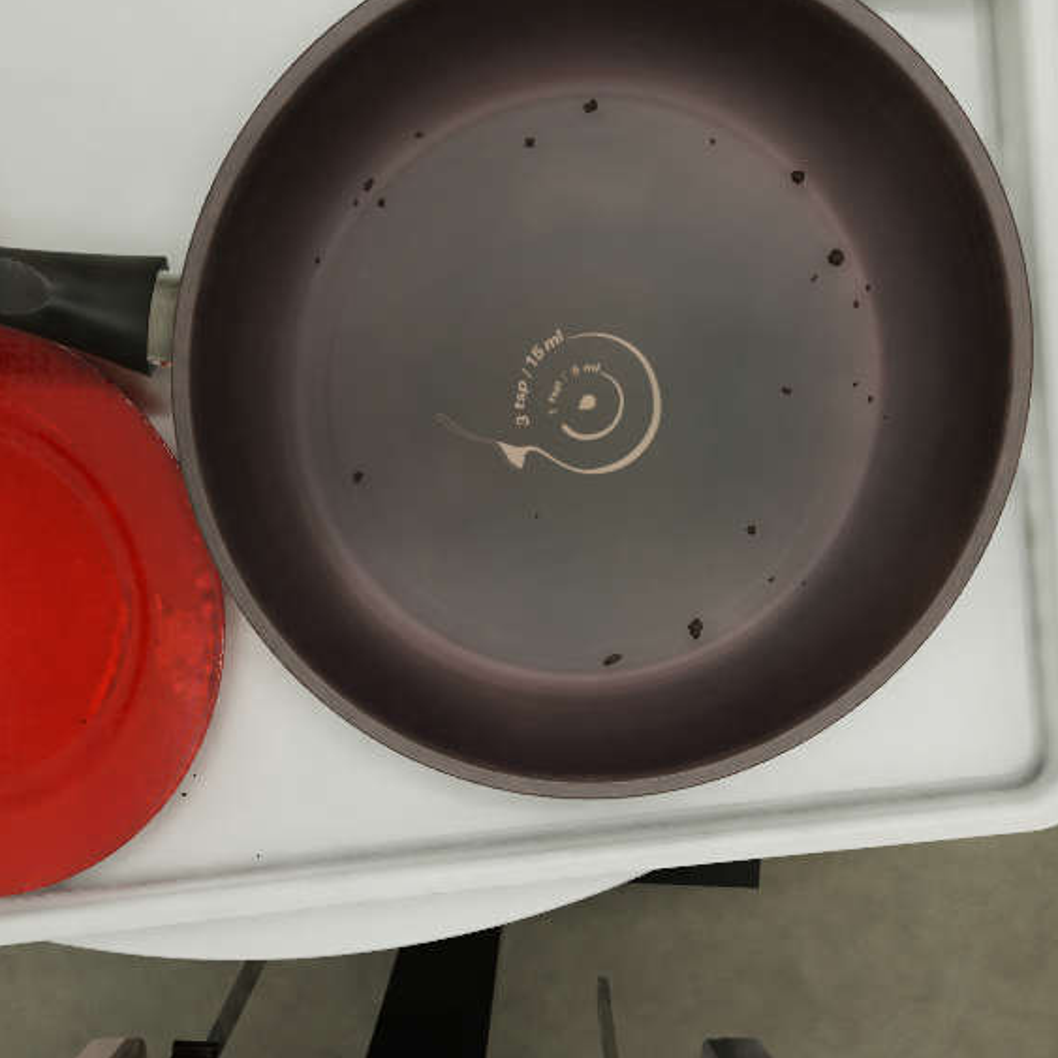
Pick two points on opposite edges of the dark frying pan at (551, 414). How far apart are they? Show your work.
True size ≈ 27.1 cm
Edge pixels: (279, 79), (486, 787)
Apparent size = √((486 − 279)² + (787 − 79)²) = 738 px
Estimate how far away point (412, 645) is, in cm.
46.5
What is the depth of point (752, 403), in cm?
44.1
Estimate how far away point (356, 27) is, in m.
0.38
